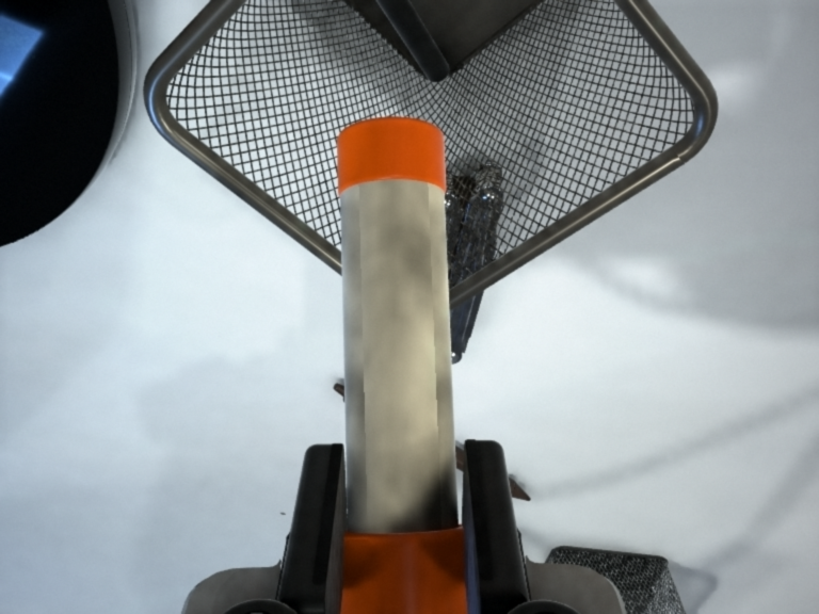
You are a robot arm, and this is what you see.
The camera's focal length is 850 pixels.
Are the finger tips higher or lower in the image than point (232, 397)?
lower
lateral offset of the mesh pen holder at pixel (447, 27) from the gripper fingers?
0.014 m right
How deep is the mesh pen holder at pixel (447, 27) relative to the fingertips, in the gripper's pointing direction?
approximately 0.179 m
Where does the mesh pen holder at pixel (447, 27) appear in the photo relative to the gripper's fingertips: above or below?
above
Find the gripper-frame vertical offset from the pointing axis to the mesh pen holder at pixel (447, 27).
0.054 m up
